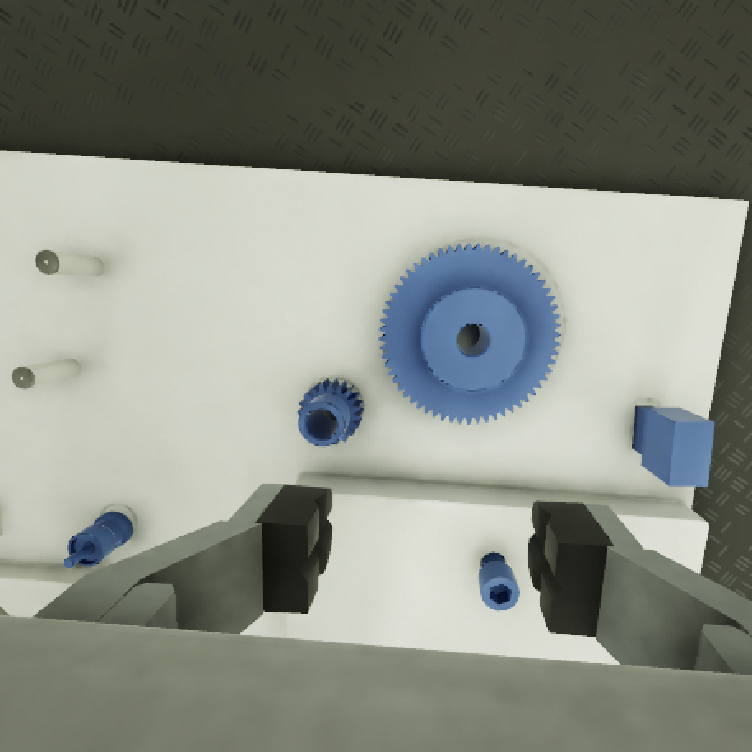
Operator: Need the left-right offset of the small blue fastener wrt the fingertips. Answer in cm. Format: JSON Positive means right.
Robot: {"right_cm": 2.2}
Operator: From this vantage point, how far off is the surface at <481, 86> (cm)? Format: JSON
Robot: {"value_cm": 13.9}
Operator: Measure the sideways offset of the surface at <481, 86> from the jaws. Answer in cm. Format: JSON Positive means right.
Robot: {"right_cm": 1.6}
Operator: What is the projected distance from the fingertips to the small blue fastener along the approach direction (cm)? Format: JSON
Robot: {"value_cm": 3.5}
